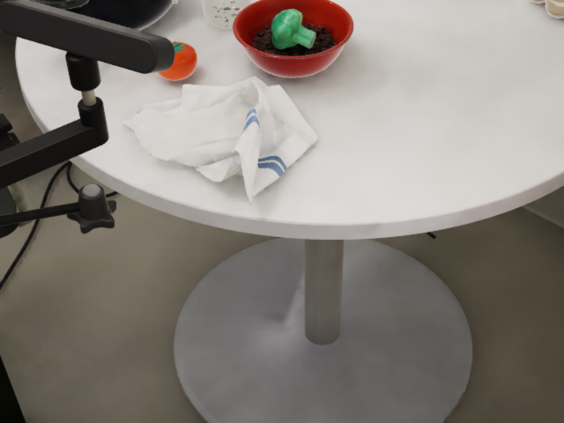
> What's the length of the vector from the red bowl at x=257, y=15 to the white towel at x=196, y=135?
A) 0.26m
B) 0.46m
A
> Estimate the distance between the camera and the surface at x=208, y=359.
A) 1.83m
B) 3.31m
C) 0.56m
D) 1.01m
A
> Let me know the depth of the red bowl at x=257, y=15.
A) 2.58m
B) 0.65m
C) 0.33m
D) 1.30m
D
